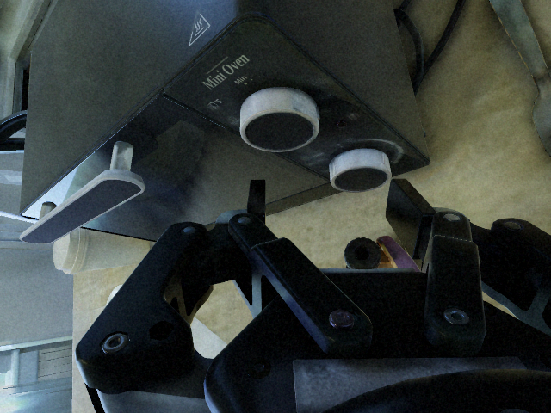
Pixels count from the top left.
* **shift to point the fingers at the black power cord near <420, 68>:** Right 100 millimeters and up 41 millimeters
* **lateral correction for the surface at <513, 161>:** Right
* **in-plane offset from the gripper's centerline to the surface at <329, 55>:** Right 3 millimeters and up 60 millimeters
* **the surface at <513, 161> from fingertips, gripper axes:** Right 145 millimeters, down 12 millimeters and forward 72 millimeters
